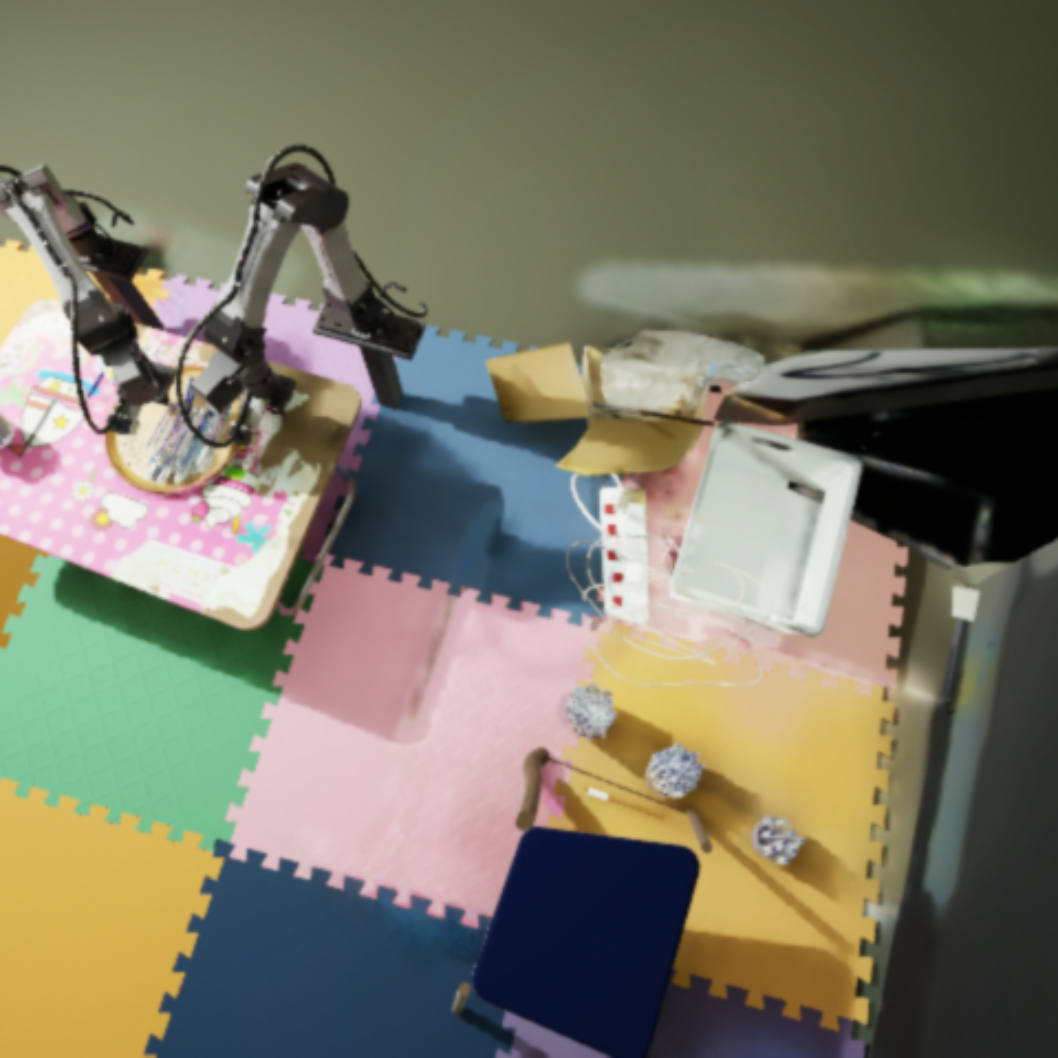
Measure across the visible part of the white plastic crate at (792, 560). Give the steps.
Physical size ≈ 29.8 cm
Opposite edges: (692, 509), (842, 550)
Apparent size = sqrt((842 - 692)^2 + (550 - 509)^2) = 156 px
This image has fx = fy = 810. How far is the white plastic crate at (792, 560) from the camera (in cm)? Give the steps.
Distance = focal length * physical size / apparent size = 810 * 29.8 / 156 = 154.7 cm
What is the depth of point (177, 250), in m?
2.061
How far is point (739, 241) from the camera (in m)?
2.025
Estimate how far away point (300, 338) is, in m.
1.947
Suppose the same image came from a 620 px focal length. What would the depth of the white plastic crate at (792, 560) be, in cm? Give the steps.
Distance = focal length * physical size / apparent size = 620 * 29.8 / 156 = 118.4 cm
